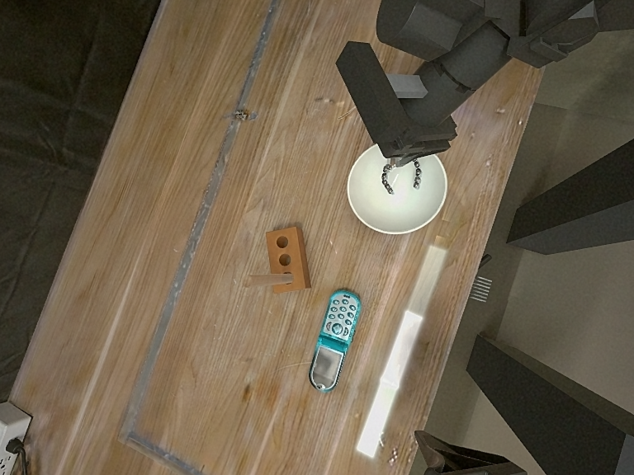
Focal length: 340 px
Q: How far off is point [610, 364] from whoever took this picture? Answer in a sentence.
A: The camera sees point [610, 364] at a depth of 118.3 centimeters.
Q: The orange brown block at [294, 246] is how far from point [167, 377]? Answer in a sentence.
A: The distance from point [167, 377] to the orange brown block at [294, 246] is 33.0 centimeters.
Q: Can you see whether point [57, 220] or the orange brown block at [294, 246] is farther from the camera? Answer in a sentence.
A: Of point [57, 220] and the orange brown block at [294, 246], the one with the larger depth is point [57, 220].
